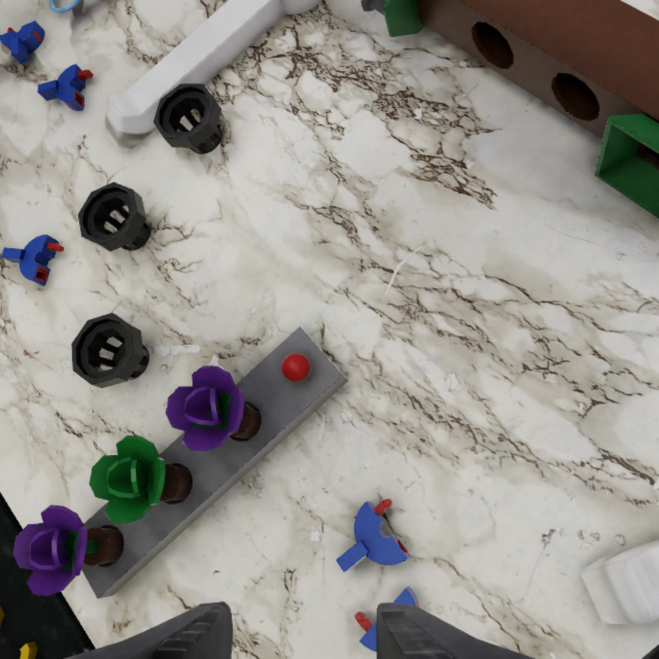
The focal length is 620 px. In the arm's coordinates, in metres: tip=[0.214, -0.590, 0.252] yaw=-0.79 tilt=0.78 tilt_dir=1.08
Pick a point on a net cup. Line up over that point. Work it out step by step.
Net cup: pixel (185, 95)
Spot straight below the gripper: (445, 542)
Gap right in the image ≈ -0.170 m
Gap up in the image ≈ 0.312 m
Image right, in the arm's axes = (cos(yaw), sin(yaw)) = (cos(-0.79), sin(-0.79)) = (0.704, -0.710)
Image up, in the arm's axes = (-sin(yaw), cos(yaw)) = (0.710, 0.704)
Move = gap right × image right + gap up × image up = -0.170 × (0.704, -0.710) + 0.312 × (0.710, 0.704) = (0.102, 0.340) m
New position = tip + move = (0.214, -0.590) + (0.102, 0.340) = (0.316, -0.250) m
Distance to move = √(0.102² + 0.340²) = 0.355 m
Lined up already (within 0.02 m)? 0.355 ≥ 0.02, so no
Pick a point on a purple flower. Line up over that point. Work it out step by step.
Purple flower: pixel (199, 413)
Spot straight below the gripper: (445, 542)
Gap right in the image ≈ -0.124 m
Gap up in the image ≈ 0.068 m
Image right, in the arm's axes = (cos(yaw), sin(yaw)) = (cos(-0.79), sin(-0.79)) = (0.704, -0.710)
Image up, in the arm's axes = (-sin(yaw), cos(yaw)) = (0.710, 0.704)
Move = gap right × image right + gap up × image up = -0.124 × (0.704, -0.710) + 0.068 × (0.710, 0.704) = (-0.039, 0.136) m
New position = tip + move = (0.214, -0.590) + (-0.039, 0.136) = (0.175, -0.454) m
Distance to move = √((-0.039)² + 0.136²) = 0.141 m
Lined up already (within 0.02 m)? 0.141 ≥ 0.02, so no
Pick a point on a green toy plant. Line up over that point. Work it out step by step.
Green toy plant: pixel (130, 477)
Spot straight below the gripper: (445, 542)
Gap right in the image ≈ -0.167 m
Gap up in the image ≈ 0.035 m
Image right, in the arm's axes = (cos(yaw), sin(yaw)) = (cos(-0.79), sin(-0.79)) = (0.704, -0.710)
Image up, in the arm's axes = (-sin(yaw), cos(yaw)) = (0.710, 0.704)
Move = gap right × image right + gap up × image up = -0.167 × (0.704, -0.710) + 0.035 × (0.710, 0.704) = (-0.093, 0.143) m
New position = tip + move = (0.214, -0.590) + (-0.093, 0.143) = (0.121, -0.447) m
Distance to move = √((-0.093)² + 0.143²) = 0.171 m
Lined up already (within 0.02 m)? 0.171 ≥ 0.02, so no
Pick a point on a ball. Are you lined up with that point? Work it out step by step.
Ball: pixel (292, 363)
Spot straight below the gripper: (445, 542)
Gap right in the image ≈ -0.082 m
Gap up in the image ≈ 0.101 m
Image right, in the arm's axes = (cos(yaw), sin(yaw)) = (cos(-0.79), sin(-0.79)) = (0.704, -0.710)
Image up, in the arm's axes = (-sin(yaw), cos(yaw)) = (0.710, 0.704)
Move = gap right × image right + gap up × image up = -0.082 × (0.704, -0.710) + 0.101 × (0.710, 0.704) = (0.014, 0.129) m
New position = tip + move = (0.214, -0.590) + (0.014, 0.129) = (0.228, -0.461) m
Distance to move = √(0.014² + 0.129²) = 0.130 m
Lined up (within 0.02 m)? 0.130 ≥ 0.02, so no
